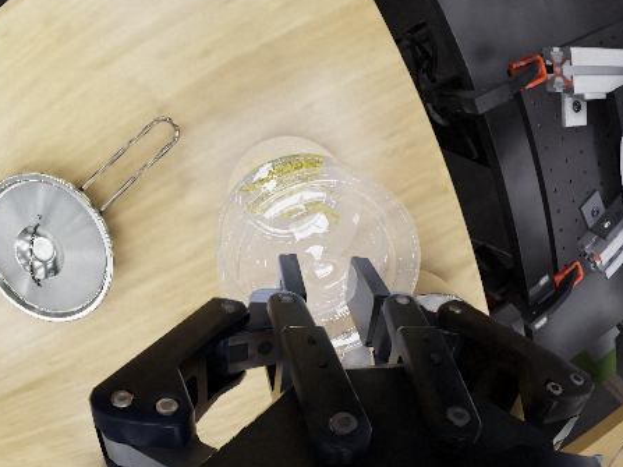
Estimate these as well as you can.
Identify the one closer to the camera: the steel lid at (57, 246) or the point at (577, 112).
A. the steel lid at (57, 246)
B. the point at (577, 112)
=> A
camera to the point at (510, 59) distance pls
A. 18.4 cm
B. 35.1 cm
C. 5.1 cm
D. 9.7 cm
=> B
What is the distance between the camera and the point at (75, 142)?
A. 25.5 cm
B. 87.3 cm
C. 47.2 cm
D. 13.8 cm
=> A
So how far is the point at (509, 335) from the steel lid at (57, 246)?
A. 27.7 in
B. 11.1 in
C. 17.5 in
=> B
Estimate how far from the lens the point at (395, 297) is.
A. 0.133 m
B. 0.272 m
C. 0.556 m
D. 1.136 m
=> A
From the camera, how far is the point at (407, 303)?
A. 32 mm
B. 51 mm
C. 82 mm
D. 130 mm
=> D
